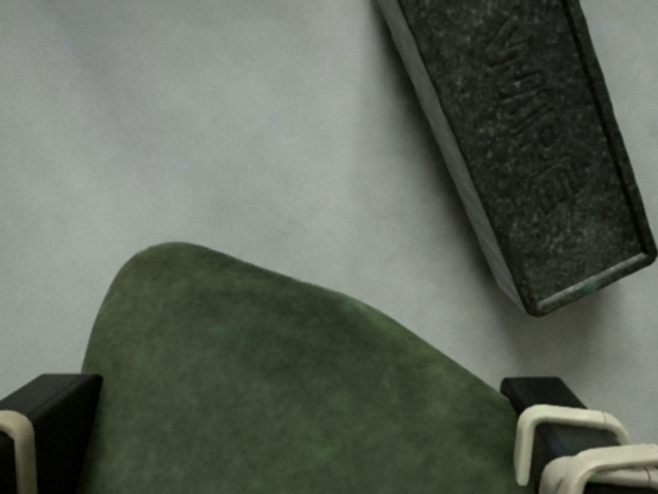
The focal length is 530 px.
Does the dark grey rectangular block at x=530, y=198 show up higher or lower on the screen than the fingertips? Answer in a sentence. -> The dark grey rectangular block at x=530, y=198 is higher in the camera image.
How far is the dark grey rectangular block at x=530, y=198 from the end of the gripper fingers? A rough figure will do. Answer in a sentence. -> The Euclidean distance from the gripper fingertips to the dark grey rectangular block is 12 centimetres.
